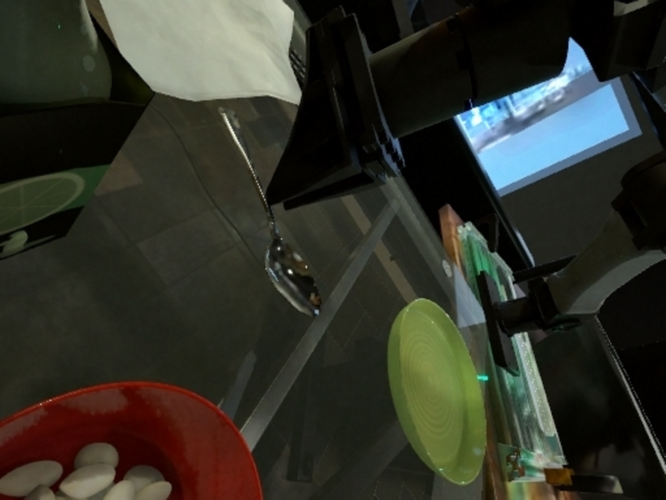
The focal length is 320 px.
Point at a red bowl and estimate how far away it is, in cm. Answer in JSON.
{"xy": [116, 409], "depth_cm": 13.0}
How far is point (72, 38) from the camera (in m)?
0.073
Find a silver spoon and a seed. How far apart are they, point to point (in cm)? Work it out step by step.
Silver spoon: pixel (293, 287), depth ≈ 25.2 cm
Seed: pixel (104, 475), depth ≈ 13.2 cm
Difference in the image plane ≈ 9.1 cm
Depth difference = 25.2 - 13.2 = 12.0 cm
Distance = sqrt(difference in the image plane^2 + depth difference^2) = sqrt(9.1^2 + 12.0^2) = 15.1 cm
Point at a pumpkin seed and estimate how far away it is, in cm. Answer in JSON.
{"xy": [27, 479], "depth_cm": 11.8}
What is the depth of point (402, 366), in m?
0.331
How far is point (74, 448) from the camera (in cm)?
13.3
